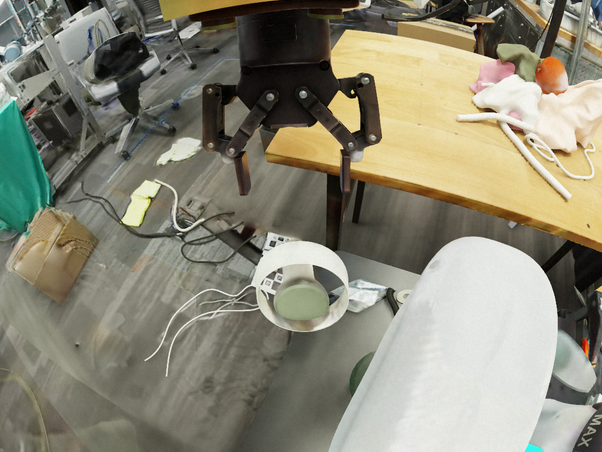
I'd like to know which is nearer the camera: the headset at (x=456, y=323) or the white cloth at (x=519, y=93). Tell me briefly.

the headset

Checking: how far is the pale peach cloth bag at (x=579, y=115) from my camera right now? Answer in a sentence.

I'd say 35.8cm.

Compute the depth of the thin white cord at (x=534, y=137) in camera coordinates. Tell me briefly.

39.6cm or so.

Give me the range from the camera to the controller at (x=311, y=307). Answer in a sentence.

Its depth is about 26.5cm.

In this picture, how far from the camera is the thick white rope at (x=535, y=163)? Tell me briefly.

38.3cm from the camera.

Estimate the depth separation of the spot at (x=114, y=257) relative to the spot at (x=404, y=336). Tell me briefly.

Estimated 128.7cm.

